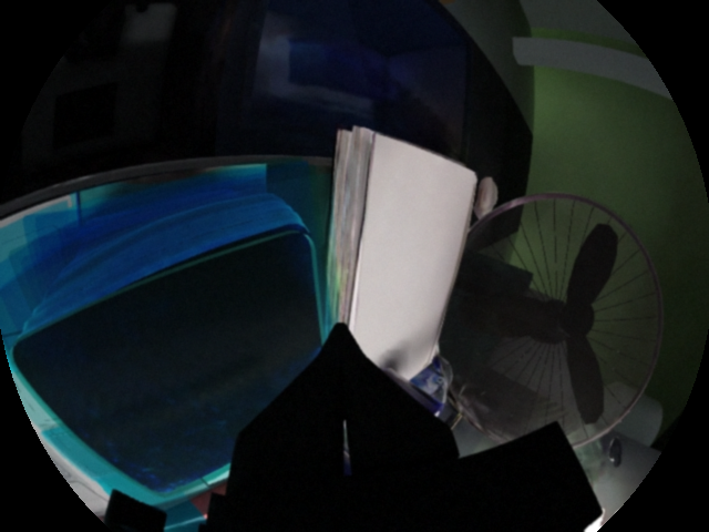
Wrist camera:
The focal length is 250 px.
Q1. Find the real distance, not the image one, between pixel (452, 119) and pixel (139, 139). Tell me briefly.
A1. Estimated: 89.4cm.

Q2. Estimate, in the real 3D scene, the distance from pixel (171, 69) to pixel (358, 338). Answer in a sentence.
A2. That's roughly 101.1cm.

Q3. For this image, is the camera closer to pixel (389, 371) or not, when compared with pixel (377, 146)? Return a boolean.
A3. False

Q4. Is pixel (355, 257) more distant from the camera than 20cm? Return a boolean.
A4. True

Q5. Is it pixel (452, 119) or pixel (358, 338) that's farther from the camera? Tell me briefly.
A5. Farther: pixel (452, 119)

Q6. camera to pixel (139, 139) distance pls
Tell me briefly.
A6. Approximately 42.3cm.

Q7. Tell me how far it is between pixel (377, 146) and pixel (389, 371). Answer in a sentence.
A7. They're about 37.0cm apart.

